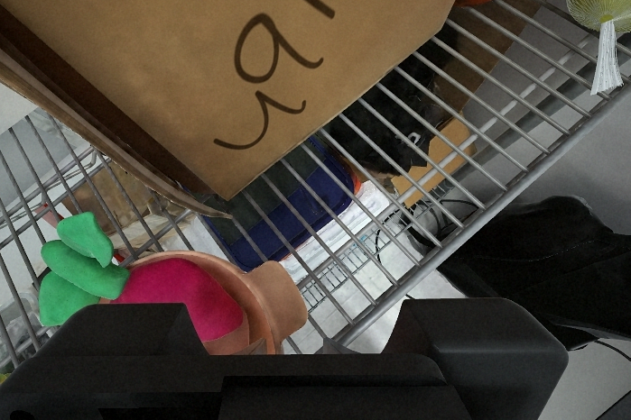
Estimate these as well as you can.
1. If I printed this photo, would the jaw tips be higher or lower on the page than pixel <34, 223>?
In the photo, the jaw tips appear lower than pixel <34, 223>.
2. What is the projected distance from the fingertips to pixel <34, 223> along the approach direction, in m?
About 0.107 m, forward only.
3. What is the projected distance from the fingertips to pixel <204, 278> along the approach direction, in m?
About 0.019 m, forward only.
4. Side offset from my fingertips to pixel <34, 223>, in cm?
22.6 cm to the left, approximately.
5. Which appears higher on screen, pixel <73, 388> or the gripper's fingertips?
In the photo, the gripper's fingertips appear higher than pixel <73, 388>.
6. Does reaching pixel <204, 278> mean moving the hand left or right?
Left!
